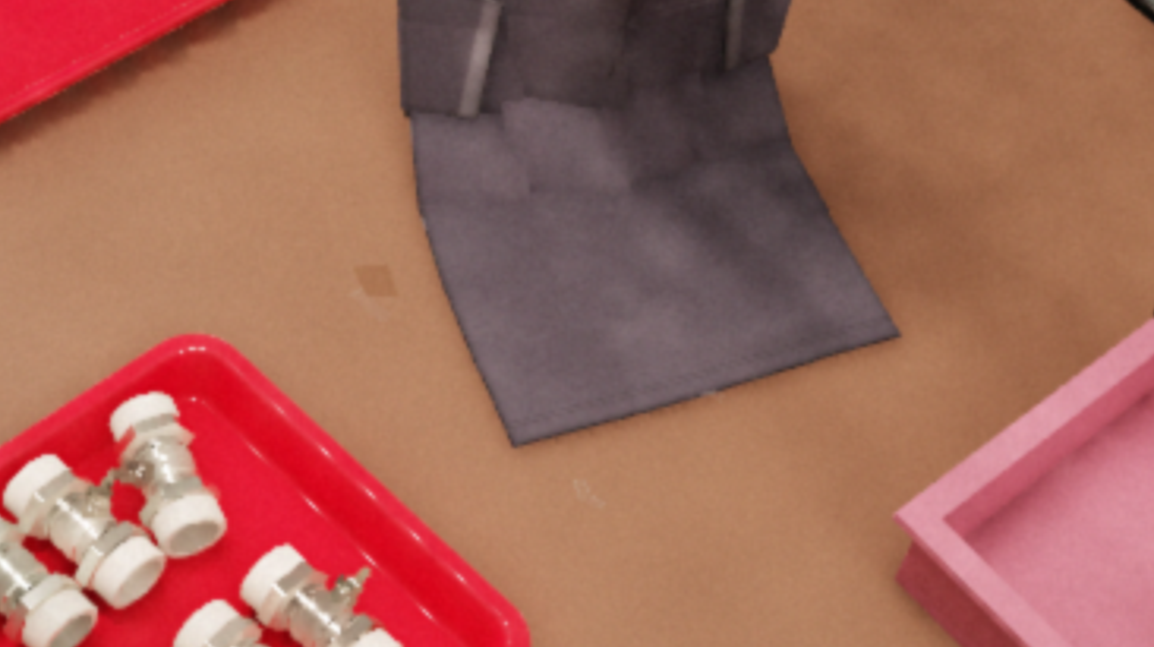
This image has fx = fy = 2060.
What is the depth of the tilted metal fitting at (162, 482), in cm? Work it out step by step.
Physical size ~ 9.0 cm
Opposite edges: (137, 423), (194, 555)
Size in pixels = sqrt((194 - 137)**2 + (555 - 423)**2) = 144 px
Depth = focal length * physical size / size in pixels = 2060 * 9.0 / 144 = 128.8 cm
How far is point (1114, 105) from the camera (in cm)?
176.3
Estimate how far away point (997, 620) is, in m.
1.304
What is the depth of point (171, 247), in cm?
145.5
